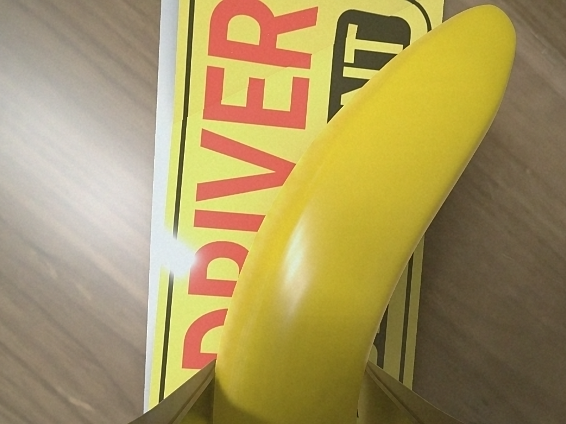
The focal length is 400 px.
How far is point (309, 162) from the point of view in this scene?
8.3cm

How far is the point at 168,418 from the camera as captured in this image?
0.064 meters

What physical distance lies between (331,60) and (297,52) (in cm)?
1.4

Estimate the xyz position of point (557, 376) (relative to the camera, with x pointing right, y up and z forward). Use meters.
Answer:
(0.114, -0.068, 0.164)

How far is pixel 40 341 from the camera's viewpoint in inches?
5.80

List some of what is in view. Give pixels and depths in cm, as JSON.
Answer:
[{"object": "yellow banana", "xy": [294, 314], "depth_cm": 7.6}]

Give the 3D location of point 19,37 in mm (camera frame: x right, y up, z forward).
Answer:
(-97, 65, 146)

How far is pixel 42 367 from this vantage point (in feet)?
0.484

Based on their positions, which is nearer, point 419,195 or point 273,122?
point 419,195

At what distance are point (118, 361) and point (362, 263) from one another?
0.116m

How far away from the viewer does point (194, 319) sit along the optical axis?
14.8 centimetres

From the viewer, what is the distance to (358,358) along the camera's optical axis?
7.8 centimetres

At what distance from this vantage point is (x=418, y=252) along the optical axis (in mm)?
155

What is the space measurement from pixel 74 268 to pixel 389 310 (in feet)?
0.396

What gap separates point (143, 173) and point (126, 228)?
22mm

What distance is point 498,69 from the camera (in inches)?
3.26

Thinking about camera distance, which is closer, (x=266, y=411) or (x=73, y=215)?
(x=266, y=411)
